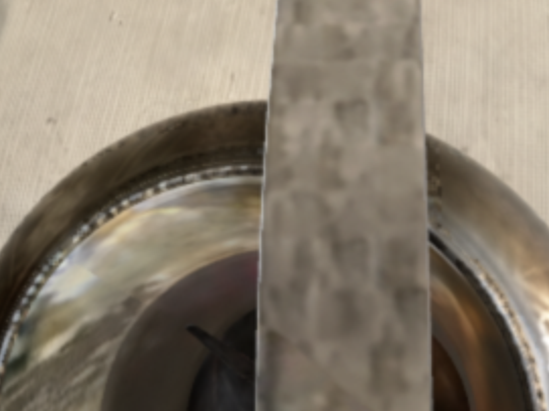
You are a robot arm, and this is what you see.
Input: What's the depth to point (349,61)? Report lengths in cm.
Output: 15.0
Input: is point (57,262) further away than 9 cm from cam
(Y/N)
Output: Y
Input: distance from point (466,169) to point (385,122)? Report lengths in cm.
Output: 3.1
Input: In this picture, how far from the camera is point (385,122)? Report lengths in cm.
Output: 14.4
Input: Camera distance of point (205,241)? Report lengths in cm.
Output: 19.7
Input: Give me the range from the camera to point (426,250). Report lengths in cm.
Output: 13.5
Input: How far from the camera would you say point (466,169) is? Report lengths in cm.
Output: 16.1
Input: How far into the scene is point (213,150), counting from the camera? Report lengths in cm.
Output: 16.5
